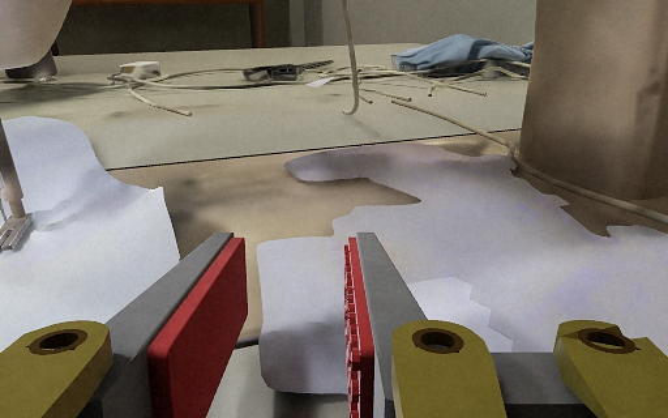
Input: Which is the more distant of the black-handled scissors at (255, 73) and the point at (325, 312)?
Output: the black-handled scissors at (255, 73)
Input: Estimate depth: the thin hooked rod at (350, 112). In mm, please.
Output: 378 mm
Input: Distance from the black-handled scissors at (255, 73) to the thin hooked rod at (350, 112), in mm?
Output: 280 mm
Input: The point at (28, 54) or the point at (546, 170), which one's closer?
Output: the point at (28, 54)
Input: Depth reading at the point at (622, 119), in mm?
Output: 224 mm
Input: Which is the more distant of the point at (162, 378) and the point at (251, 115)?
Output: the point at (251, 115)
